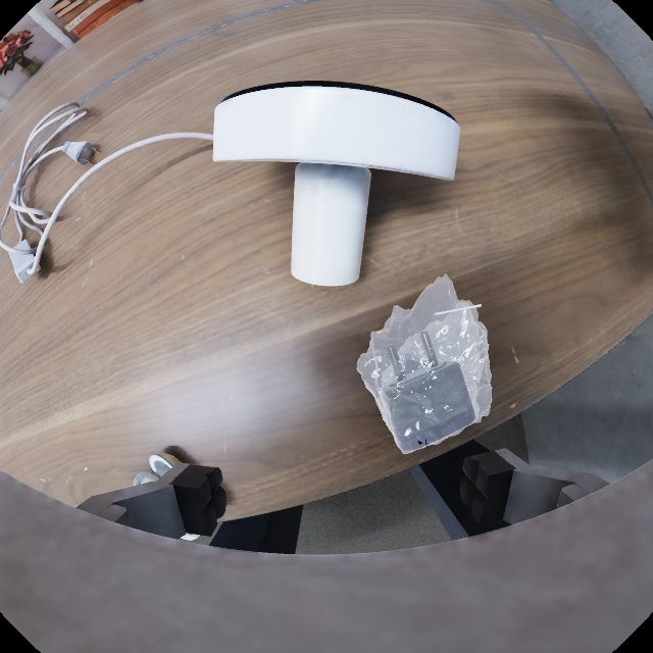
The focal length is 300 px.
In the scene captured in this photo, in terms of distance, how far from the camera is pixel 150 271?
7.37 inches

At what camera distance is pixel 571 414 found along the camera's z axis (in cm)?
70.1

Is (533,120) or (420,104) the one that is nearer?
(420,104)

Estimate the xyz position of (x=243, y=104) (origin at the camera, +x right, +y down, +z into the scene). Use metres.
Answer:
(-0.029, -0.079, 0.083)

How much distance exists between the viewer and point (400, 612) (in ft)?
0.073

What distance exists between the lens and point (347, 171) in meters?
0.123

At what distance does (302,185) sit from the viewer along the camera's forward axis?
0.131m

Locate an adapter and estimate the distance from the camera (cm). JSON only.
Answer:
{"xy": [443, 370], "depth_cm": 13.4}

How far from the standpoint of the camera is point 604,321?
180 mm

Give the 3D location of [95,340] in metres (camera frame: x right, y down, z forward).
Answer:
(-0.181, 0.011, 0.186)

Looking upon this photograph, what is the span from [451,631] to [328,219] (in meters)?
0.143

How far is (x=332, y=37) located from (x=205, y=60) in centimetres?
12.8

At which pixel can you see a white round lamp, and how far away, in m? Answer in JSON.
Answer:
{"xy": [324, 132], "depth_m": 0.080}

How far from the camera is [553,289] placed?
182 mm

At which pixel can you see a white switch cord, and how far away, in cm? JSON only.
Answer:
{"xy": [28, 262], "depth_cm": 16.4}

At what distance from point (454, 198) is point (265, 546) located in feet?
2.161

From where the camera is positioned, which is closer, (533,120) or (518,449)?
(533,120)

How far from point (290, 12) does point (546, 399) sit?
1.197 meters

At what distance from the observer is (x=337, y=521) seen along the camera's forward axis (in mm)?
1017
